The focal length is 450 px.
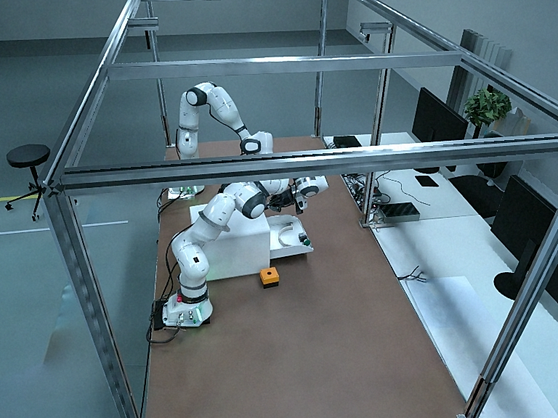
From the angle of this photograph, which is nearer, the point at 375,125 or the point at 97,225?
the point at 375,125

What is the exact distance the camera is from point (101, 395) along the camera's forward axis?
252.3 cm

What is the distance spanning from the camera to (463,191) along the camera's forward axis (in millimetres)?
3428

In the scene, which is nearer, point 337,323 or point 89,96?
point 89,96

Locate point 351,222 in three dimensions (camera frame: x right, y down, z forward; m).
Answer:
(0.428, 0.080, 2.645)

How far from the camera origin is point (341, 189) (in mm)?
2933

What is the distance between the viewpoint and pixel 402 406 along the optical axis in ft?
5.589

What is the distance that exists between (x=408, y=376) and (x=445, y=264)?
30.47 inches

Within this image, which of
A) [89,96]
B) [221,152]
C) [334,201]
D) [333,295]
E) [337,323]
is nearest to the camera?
[89,96]

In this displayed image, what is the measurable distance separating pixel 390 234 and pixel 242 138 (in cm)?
102.0

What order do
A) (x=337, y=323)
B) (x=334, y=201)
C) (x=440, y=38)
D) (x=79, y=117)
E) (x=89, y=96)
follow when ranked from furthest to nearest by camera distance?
(x=334, y=201) > (x=337, y=323) > (x=440, y=38) > (x=89, y=96) > (x=79, y=117)

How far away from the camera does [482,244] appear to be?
2.514m

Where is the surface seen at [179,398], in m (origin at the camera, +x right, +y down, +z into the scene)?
(-0.380, 0.729, 1.715)

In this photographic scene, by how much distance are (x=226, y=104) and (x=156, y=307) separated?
3.679ft

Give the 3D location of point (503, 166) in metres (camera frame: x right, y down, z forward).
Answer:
(1.665, -0.315, 3.311)

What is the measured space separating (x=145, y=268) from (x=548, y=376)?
261.7 cm

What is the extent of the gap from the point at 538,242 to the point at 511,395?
0.715 metres

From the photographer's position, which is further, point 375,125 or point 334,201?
point 334,201

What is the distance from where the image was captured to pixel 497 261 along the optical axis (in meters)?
2.402

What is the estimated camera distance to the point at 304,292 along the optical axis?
2.181m

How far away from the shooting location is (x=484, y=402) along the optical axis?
158.2 centimetres

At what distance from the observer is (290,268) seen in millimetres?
2313

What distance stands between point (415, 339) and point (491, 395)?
1.146ft
